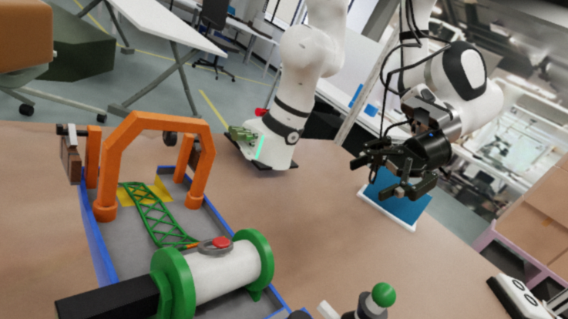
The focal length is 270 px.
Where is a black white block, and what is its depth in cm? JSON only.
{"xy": [517, 291], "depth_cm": 87.0}
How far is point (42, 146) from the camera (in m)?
0.538
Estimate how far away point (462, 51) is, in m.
0.480
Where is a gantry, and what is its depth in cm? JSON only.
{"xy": [107, 177], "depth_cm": 22.5}
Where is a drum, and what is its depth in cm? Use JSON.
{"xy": [256, 263], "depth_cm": 22.3}
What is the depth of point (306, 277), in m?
0.580
